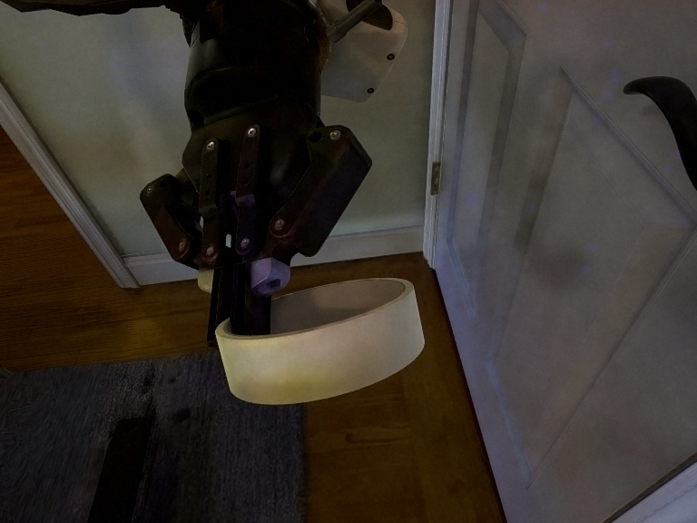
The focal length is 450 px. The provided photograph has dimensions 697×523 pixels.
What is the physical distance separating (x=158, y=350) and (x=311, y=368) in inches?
50.03

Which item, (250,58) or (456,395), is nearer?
(250,58)

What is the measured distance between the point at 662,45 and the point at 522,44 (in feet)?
0.934

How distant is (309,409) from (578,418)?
2.371 ft

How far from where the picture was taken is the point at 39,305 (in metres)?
1.444

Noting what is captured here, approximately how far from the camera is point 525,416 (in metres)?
0.722

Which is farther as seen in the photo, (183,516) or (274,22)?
(183,516)

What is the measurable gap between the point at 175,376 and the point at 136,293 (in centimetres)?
37.2

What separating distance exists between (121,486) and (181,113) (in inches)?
32.84

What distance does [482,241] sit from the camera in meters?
0.865

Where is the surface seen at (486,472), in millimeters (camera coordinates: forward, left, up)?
(992, -306, -467)

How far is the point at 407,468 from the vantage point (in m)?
1.012

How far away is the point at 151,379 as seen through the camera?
47.92 inches

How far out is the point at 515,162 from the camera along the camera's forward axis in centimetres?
63.3

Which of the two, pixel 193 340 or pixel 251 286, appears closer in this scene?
pixel 251 286

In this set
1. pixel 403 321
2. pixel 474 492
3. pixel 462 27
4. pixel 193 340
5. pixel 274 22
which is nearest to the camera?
pixel 403 321

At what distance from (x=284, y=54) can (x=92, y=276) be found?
5.049 feet

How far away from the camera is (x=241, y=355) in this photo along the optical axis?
16.2 centimetres

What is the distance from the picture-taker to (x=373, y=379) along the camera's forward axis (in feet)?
0.520

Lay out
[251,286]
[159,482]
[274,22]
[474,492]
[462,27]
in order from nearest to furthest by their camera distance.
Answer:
[251,286], [274,22], [462,27], [474,492], [159,482]

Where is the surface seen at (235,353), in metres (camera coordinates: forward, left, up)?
(0.164, 0.041, -0.034)

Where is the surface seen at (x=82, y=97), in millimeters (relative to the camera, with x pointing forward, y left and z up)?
(1001, 594, 365)

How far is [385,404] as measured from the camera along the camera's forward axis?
111.9 cm
